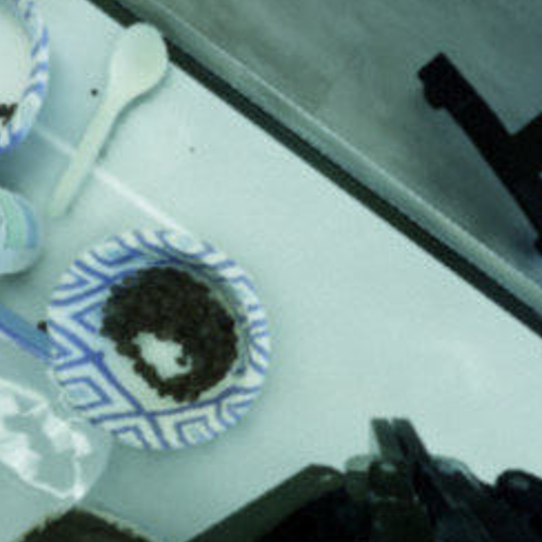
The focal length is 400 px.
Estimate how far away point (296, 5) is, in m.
1.070
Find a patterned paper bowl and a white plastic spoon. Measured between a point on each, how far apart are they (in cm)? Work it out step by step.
Patterned paper bowl: pixel (132, 420), depth: about 28.7 cm
White plastic spoon: pixel (141, 72), depth: about 28.3 cm
Offset in the image plane: about 24.7 cm
Depth offset = 28.7 - 28.3 = 0.4 cm
Total distance = sqrt(offset in the image plane^2 + depth offset^2) = sqrt(24.7^2 + 0.4^2) = 24.7 cm
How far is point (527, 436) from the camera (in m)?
0.311
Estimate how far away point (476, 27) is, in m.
1.066
